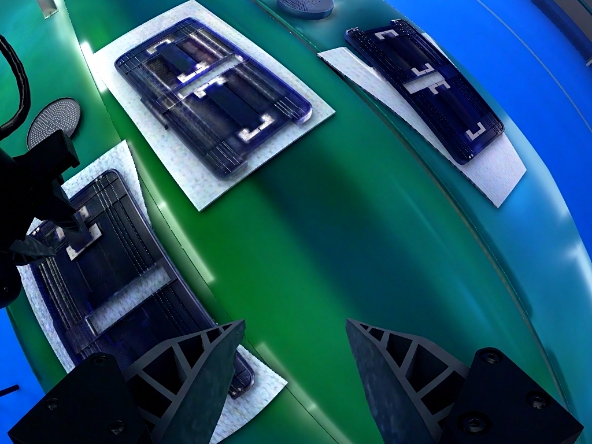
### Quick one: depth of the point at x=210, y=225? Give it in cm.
30.8 centimeters

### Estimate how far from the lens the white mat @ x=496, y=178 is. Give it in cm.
38.1 centimeters

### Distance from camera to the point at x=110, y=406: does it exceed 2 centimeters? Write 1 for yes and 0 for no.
1

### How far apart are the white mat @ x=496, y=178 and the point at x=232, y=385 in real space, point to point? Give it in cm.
45.4 centimeters

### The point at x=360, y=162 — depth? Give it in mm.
356 millimeters

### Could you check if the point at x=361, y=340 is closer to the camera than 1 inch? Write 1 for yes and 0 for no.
0

